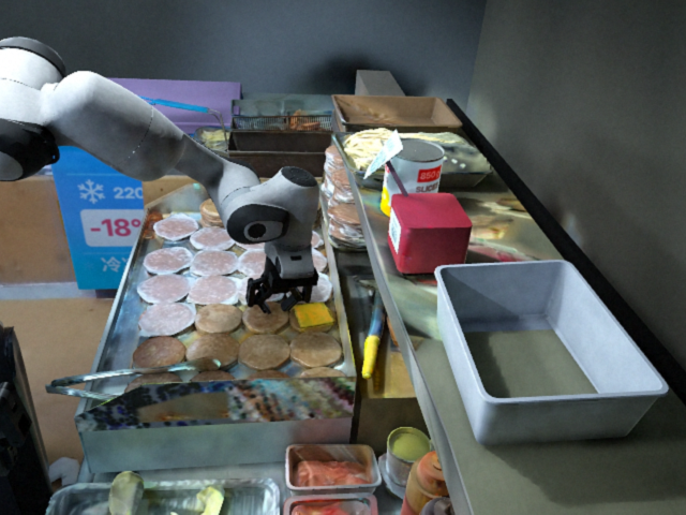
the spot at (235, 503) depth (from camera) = 1037 millimeters.
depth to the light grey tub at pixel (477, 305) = 803 millimeters.
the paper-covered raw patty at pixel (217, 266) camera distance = 1382 millimeters.
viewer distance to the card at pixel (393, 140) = 950 millimeters.
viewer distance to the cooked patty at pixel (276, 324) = 1218 millimeters.
